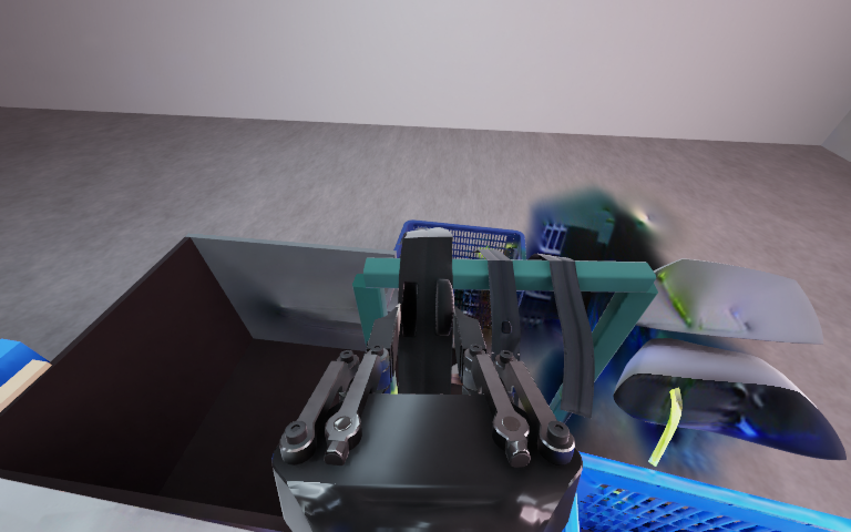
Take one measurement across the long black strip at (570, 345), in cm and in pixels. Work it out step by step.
Real size ≈ 19.0 cm
Edges: (550, 254), (586, 417)
Size in pixels = √((586 - 550)² + (417 - 254)²) = 167 px
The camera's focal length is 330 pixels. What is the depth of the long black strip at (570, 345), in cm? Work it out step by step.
Depth = focal length × real size / size in pixels = 330 × 19.0 / 167 = 37.5 cm
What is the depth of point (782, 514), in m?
0.568
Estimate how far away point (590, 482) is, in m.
0.667
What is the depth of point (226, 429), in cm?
101.3
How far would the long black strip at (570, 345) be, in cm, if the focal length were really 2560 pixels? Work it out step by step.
Depth = focal length × real size / size in pixels = 2560 × 19.0 / 167 = 291.3 cm
